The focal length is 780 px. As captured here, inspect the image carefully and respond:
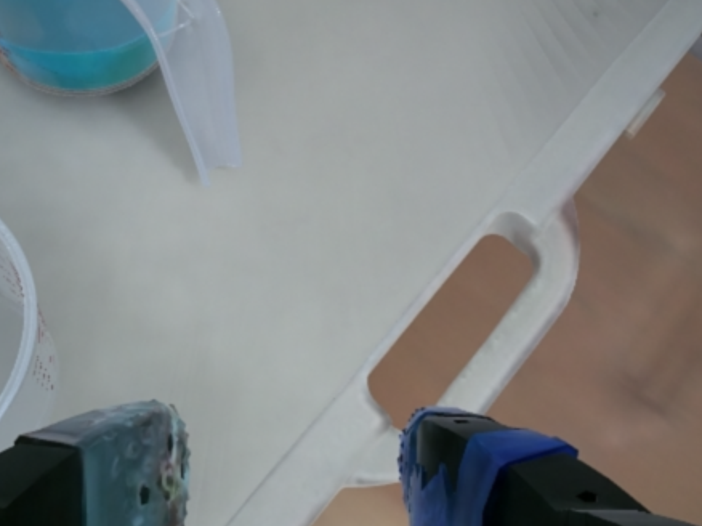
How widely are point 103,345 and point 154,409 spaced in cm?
19.6

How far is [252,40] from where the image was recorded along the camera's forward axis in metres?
0.34

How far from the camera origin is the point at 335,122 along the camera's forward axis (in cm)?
33.2

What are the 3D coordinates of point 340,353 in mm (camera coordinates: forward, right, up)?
(296, -4, -35)

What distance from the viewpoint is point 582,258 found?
0.57m

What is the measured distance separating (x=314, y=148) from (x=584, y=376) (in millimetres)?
307

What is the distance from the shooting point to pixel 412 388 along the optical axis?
0.52 metres

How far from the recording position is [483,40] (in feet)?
1.17

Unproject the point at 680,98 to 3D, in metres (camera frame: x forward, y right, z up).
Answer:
(0.640, 0.266, 0.133)

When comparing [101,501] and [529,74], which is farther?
[529,74]

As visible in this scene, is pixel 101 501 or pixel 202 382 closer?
pixel 101 501

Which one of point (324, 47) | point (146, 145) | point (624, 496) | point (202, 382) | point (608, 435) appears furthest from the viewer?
point (608, 435)

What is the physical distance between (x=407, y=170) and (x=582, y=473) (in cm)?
25.3

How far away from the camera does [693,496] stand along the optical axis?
20.58 inches

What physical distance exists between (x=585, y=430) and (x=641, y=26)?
27.4cm

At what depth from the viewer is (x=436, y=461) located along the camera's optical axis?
0.321 feet

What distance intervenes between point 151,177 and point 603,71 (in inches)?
8.20

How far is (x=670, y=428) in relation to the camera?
0.54 meters

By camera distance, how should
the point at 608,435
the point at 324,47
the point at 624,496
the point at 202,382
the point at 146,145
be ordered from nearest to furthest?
the point at 624,496 < the point at 202,382 < the point at 146,145 < the point at 324,47 < the point at 608,435

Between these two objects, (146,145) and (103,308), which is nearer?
(103,308)

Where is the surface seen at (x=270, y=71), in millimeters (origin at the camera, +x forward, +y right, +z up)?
(336, -35, 83)

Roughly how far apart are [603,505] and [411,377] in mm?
451

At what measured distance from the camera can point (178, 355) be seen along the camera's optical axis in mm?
287
